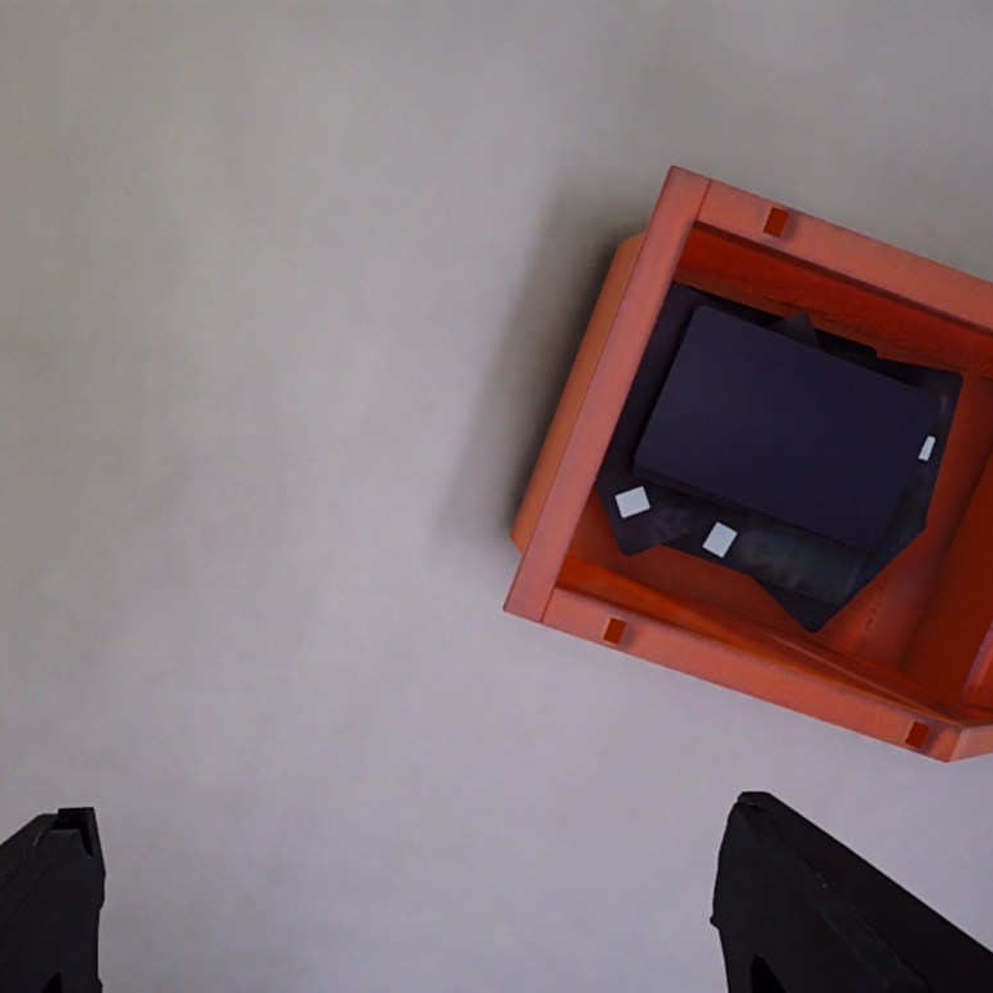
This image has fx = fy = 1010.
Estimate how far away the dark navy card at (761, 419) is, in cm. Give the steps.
Real size ≈ 8.6 cm
Opposite edges: (664, 381), (908, 478)
Apparent size = sqrt((908 - 664)^2 + (478 - 381)^2) = 263 px
Depth = focal length * real size / apparent size = 1010 * 8.6 / 263 = 33.0 cm
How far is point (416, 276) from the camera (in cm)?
33.5
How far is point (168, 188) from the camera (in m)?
0.33
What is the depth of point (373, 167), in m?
0.33
